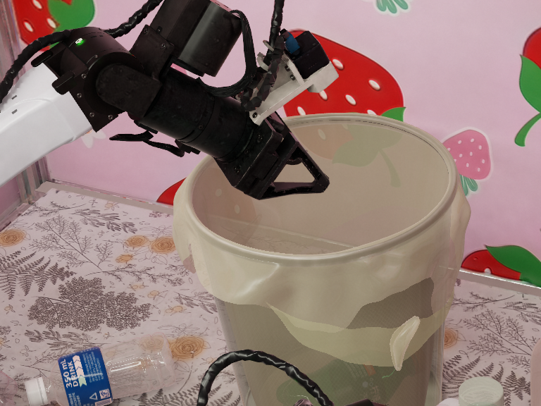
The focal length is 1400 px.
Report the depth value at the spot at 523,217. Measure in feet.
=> 5.4
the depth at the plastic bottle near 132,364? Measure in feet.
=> 5.0
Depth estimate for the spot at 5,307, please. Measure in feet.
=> 5.7
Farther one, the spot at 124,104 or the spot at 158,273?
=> spot at 158,273
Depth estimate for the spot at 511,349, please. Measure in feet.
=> 5.1
